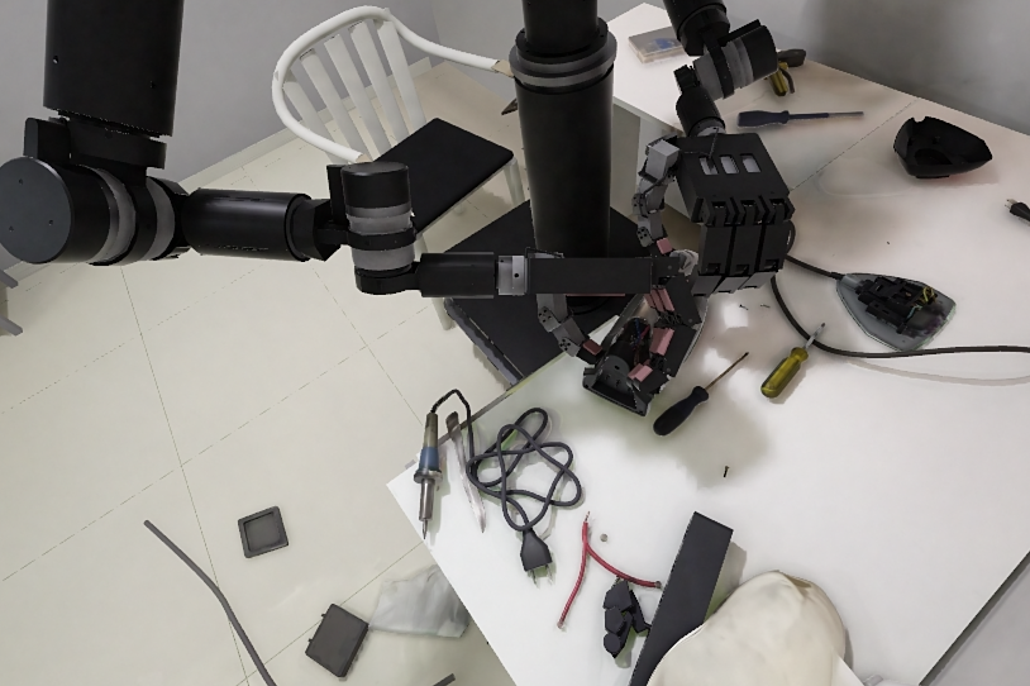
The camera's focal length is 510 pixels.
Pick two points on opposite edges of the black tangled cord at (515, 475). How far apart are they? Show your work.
Physical size: about 12.6 cm
Opposite edges: (486, 493), (566, 444)
Apparent size = sqrt((566 - 486)^2 + (493 - 444)^2) = 94 px
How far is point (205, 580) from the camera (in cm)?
140.0
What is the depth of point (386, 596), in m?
1.29
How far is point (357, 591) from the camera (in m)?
1.33
